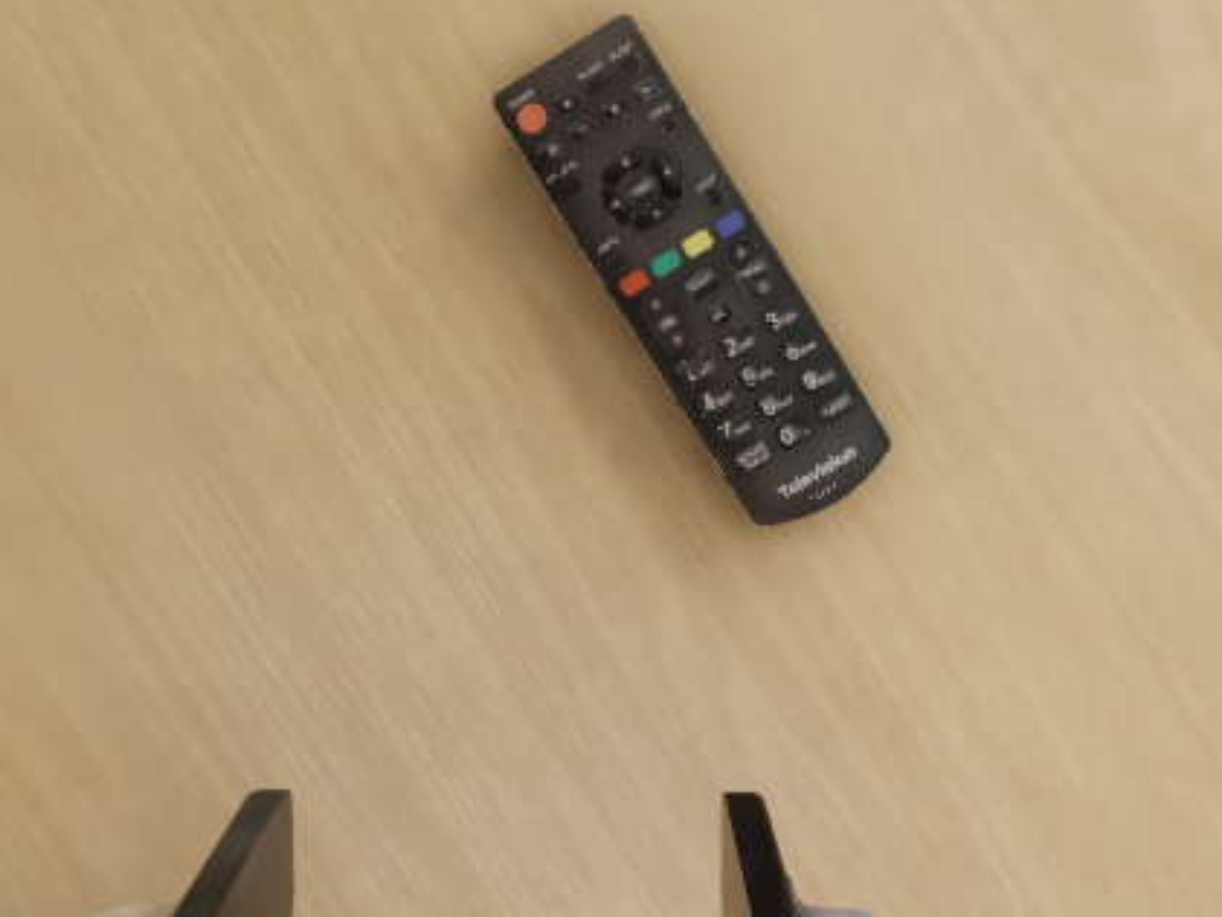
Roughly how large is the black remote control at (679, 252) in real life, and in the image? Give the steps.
Actual size ≈ 16.0 cm
Endpoints: (557, 53), (835, 504)
Apparent size = √((835 − 557)² + (504 − 53)²) = 530 px
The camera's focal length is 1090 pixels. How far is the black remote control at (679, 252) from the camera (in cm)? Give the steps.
Distance from the camera = focal length × actual size ÷ apparent size = 1090 × 16.0 ÷ 530 = 32.9 cm
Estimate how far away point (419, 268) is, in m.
0.351
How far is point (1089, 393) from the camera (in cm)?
35.8
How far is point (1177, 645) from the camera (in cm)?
36.5
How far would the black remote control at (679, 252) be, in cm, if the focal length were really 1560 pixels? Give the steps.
Distance from the camera = focal length × actual size ÷ apparent size = 1560 × 16.0 ÷ 530 = 47.1 cm
